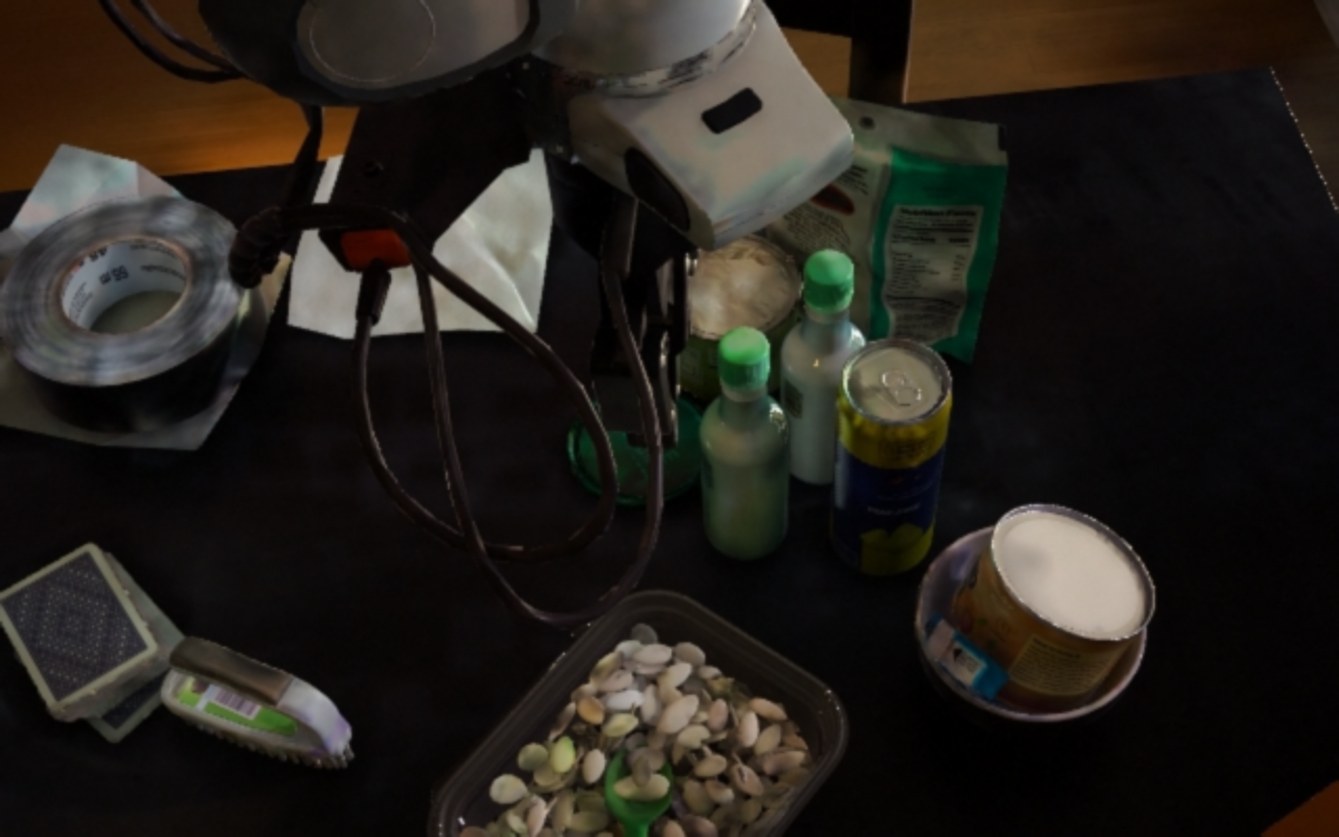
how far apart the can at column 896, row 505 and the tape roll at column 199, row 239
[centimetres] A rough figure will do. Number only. 47
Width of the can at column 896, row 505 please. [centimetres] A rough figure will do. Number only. 6
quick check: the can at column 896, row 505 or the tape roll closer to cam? can
